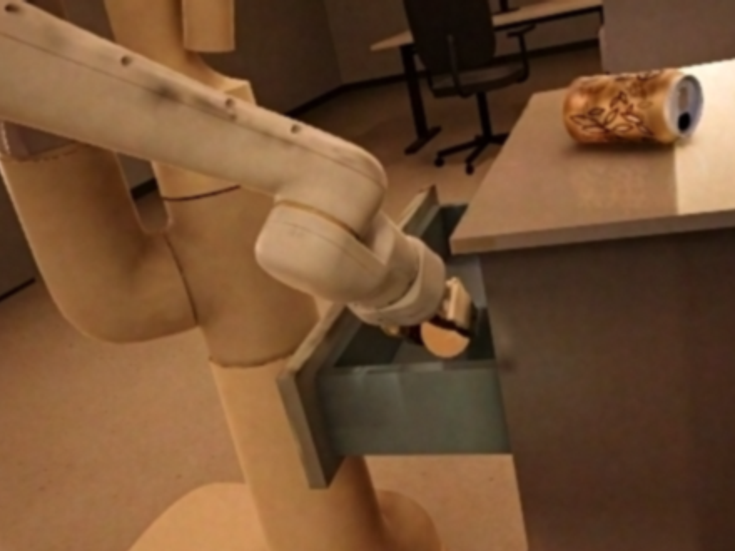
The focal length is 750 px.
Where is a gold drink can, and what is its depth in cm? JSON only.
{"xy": [598, 112], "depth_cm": 70.2}
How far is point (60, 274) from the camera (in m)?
0.810
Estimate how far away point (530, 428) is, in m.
0.640
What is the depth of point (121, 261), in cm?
82.2
